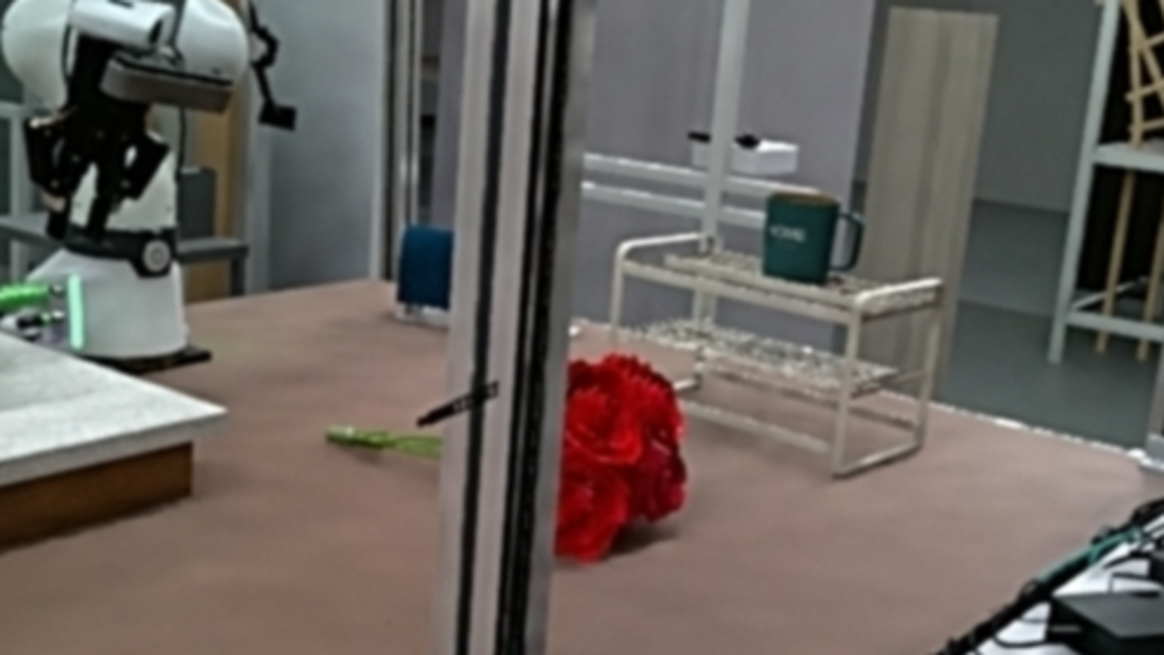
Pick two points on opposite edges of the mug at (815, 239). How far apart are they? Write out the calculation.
Physical span ≈ 10.4 cm
Edge pixels: (763, 235), (862, 244)
Span in pixels = √((862 - 763)² + (244 - 235)²) = 99 px
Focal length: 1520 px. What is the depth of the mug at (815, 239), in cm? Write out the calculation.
Depth = focal length × physical span / span in pixels = 1520 × 10.4 / 99 = 159.7 cm
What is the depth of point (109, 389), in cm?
133.3
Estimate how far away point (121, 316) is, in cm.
166.0
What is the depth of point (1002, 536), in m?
1.38
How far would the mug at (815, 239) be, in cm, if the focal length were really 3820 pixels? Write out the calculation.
Depth = focal length × physical span / span in pixels = 3820 × 10.4 / 99 = 401.3 cm
